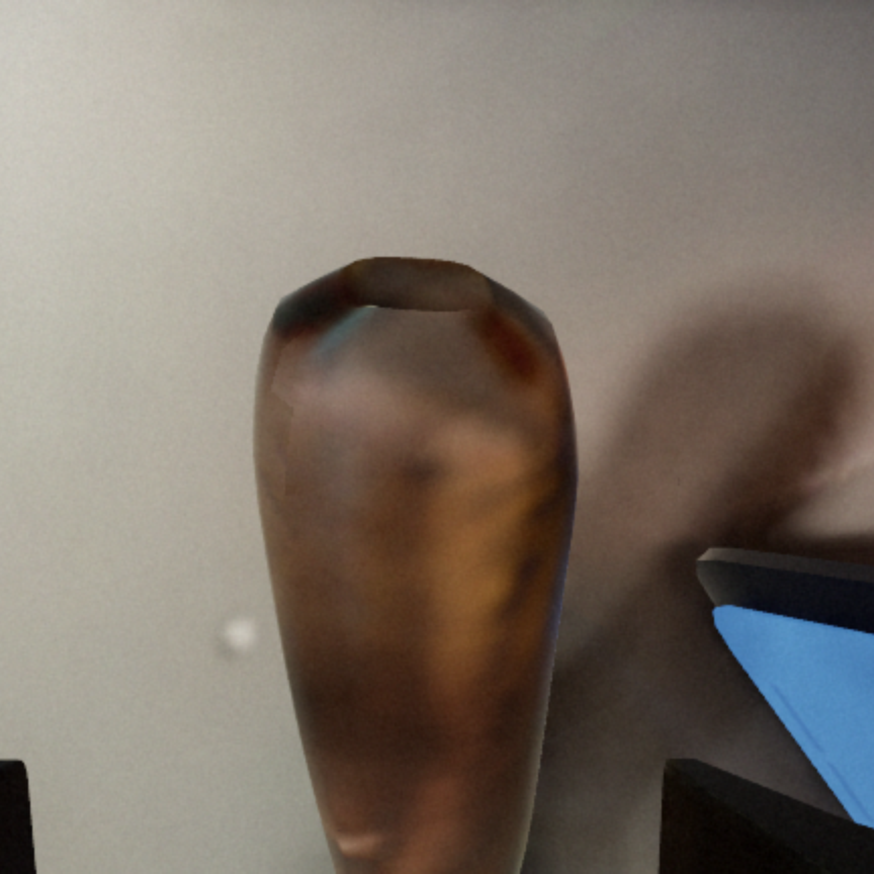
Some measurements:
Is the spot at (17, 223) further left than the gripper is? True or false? true
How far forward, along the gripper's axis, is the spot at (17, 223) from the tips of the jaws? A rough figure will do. Close to 0.09 meters.
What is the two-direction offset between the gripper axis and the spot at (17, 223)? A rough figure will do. You'd move 0.05 meters to the left and 0.04 meters up.
